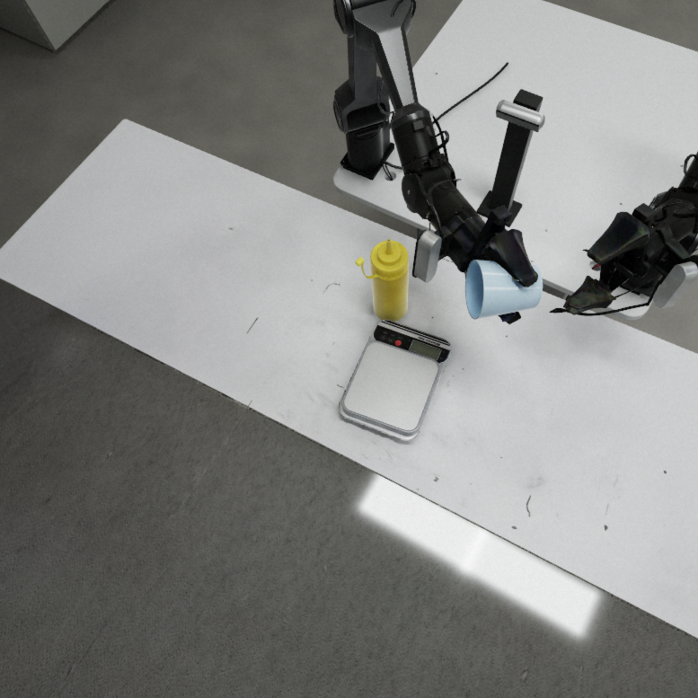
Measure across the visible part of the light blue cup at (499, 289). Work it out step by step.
Real span: about 10.3 cm
Edge pixels: (465, 289), (542, 289)
Span in pixels = 542 - 465 = 77 px
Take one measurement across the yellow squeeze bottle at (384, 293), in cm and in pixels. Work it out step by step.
Real span: about 6.0 cm
Edge pixels: (373, 293), (407, 293)
Span in pixels = 407 - 373 = 34 px
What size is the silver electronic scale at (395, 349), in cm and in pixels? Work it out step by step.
Real span: about 20.2 cm
Edge pixels: (374, 429), (415, 328)
Span in pixels = sqrt((415 - 374)^2 + (429 - 328)^2) = 109 px
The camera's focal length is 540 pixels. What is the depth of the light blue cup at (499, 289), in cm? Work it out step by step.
Distance from the camera = focal length * real span / span in pixels = 540 * 10.3 / 77 = 72.2 cm
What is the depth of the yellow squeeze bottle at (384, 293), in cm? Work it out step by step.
Distance from the camera = focal length * real span / span in pixels = 540 * 6.0 / 34 = 95.3 cm
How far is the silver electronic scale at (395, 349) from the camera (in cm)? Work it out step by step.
Distance from the camera = focal length * real span / span in pixels = 540 * 20.2 / 109 = 100.1 cm
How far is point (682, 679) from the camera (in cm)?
71.1
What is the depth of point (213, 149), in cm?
214.9
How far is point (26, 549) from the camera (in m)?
0.80
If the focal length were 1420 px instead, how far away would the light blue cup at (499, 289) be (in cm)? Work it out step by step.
Distance from the camera = focal length * real span / span in pixels = 1420 * 10.3 / 77 = 189.9 cm
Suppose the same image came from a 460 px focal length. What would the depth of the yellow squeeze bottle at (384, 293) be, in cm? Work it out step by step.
Distance from the camera = focal length * real span / span in pixels = 460 * 6.0 / 34 = 81.2 cm
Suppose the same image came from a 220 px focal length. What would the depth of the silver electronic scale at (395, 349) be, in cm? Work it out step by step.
Distance from the camera = focal length * real span / span in pixels = 220 * 20.2 / 109 = 40.8 cm
